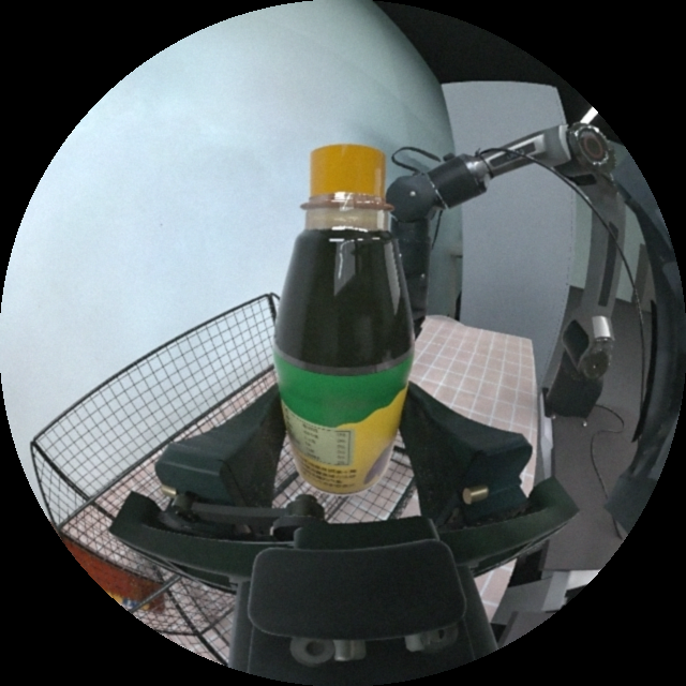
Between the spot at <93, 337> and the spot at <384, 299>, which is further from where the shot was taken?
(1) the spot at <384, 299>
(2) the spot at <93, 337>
2
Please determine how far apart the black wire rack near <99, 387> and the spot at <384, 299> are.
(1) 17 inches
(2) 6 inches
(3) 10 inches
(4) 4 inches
3
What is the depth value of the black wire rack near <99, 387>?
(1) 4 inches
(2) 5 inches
2
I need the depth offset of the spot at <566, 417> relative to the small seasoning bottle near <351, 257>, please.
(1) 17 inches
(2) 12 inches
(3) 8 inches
3
